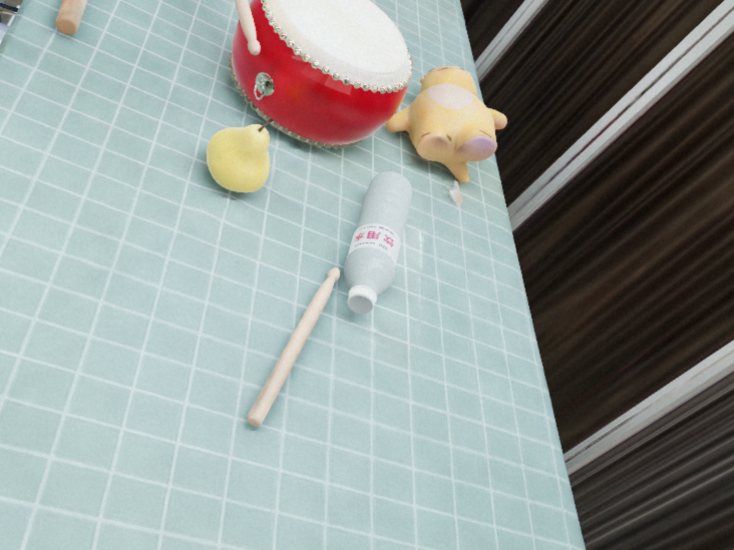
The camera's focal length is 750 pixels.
<question>Width across the plastic water bottle seen at (381,201), please. I need it in cm. Use a full sentence.</question>
<answer>The plastic water bottle seen at (381,201) is roughly 5.7 centimeters across.</answer>
<question>Which one's further back, the yellow toy animal seen at (469,130) or the pear seen at (244,146)? Use a full sentence.</question>
<answer>Between the pear seen at (244,146) and the yellow toy animal seen at (469,130), the one that lies farther from the camera is the yellow toy animal.</answer>
<question>Width of the pear seen at (244,146) please. I need it in cm. Use a full sentence.</question>
<answer>The pear seen at (244,146) measures 7.0 centimeters across.</answer>
<question>How far does the camera sit from the plastic water bottle seen at (381,201), in cm? Use a full sentence.</question>
<answer>The photo places the plastic water bottle seen at (381,201) at a depth of 92.4 centimeters.</answer>
